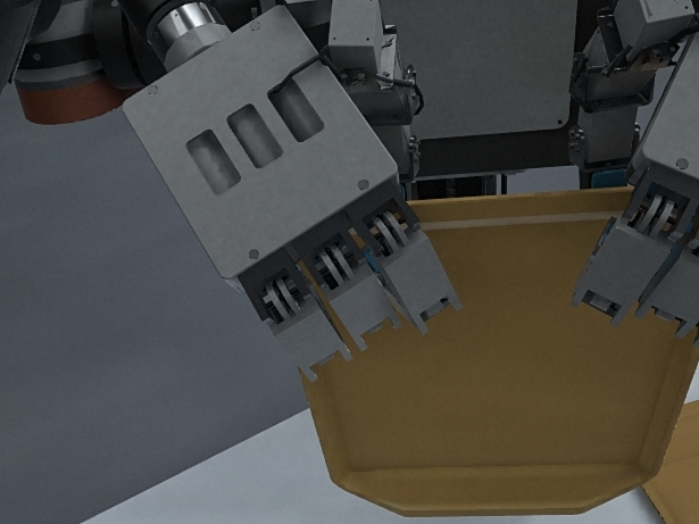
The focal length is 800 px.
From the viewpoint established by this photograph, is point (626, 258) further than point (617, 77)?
No

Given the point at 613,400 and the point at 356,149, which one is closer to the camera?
the point at 356,149

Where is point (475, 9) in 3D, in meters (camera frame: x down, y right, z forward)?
(-0.246, 0.123, 0.780)

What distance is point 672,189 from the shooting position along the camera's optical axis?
1.215 ft

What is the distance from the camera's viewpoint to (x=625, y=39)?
1.355 ft

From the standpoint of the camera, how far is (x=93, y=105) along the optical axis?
902 mm

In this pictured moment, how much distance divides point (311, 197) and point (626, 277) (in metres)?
0.159

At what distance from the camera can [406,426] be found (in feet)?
2.426

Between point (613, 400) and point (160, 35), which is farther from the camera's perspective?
point (613, 400)

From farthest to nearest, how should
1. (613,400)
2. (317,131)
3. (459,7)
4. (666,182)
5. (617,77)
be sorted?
(459,7) > (613,400) > (617,77) > (317,131) > (666,182)

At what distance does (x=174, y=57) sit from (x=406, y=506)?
1.796 ft

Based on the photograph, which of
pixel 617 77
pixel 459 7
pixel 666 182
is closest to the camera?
pixel 666 182

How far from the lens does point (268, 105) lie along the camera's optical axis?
40.0 cm

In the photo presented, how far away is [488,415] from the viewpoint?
72.0 cm

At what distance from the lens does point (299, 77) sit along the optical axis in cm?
40.2

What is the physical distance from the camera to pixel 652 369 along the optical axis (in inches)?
25.95

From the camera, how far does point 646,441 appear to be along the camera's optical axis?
744 millimetres

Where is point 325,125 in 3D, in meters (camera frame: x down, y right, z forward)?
(-0.067, -0.012, 0.394)

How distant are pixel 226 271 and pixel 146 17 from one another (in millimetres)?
148

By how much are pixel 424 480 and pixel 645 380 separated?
0.245 metres

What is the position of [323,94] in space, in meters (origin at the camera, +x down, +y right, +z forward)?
(-0.083, -0.013, 0.398)

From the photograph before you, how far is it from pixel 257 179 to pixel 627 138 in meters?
0.227

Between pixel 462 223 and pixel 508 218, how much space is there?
0.098 ft
